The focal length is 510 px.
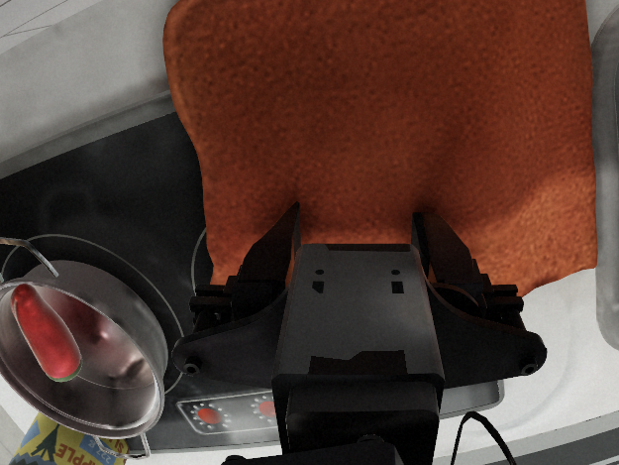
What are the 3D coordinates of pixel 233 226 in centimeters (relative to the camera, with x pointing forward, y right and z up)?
(18.7, -2.8, 0.2)

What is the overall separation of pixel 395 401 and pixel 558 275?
149 millimetres

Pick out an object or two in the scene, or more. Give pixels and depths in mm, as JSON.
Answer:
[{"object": "metal pot", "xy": [74, 290], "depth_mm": 188}, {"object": "red chili pepper", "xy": [52, 342], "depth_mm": 205}]

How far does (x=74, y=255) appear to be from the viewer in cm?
21.5

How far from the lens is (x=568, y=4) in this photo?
0.144 metres

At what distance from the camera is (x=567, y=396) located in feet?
0.791

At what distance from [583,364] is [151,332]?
21.3 cm

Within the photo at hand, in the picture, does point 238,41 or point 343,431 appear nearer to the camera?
point 343,431

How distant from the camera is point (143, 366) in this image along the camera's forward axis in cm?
24.2

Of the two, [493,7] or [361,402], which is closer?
[361,402]

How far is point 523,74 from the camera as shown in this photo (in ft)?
0.510

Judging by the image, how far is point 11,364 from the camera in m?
0.224

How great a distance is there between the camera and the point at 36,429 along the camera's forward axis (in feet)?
0.818

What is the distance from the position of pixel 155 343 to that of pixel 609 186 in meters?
0.205

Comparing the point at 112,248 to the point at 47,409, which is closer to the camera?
the point at 112,248

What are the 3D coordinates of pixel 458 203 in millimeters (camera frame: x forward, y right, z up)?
(173, 53, 10)

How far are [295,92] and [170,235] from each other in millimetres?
83

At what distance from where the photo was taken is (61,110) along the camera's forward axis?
0.189 meters
